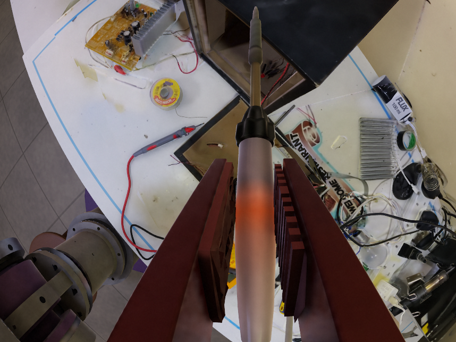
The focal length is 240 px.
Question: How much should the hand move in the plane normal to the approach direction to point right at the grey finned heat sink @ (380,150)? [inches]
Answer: right 10.0 in, down 3.6 in

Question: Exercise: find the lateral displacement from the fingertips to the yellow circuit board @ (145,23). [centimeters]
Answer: left 17.3 cm

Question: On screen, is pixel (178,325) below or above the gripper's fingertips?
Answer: below

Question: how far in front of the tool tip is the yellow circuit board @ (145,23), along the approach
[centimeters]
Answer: 28.8 cm

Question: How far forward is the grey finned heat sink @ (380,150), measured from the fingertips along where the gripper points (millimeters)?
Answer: 349 mm

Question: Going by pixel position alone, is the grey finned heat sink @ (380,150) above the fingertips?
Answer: yes

